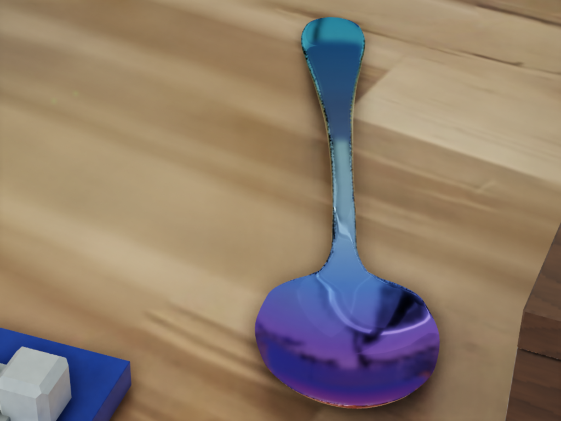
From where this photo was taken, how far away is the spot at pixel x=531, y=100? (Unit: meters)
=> 0.439 m.
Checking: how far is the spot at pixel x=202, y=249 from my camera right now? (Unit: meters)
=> 0.374 m.
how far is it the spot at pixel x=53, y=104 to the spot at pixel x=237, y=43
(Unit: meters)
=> 0.070 m.
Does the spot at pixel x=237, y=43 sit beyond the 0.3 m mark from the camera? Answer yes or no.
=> Yes.
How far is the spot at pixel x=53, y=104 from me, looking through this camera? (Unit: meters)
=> 0.431 m.
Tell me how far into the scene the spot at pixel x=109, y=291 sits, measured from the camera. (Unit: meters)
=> 0.358 m.
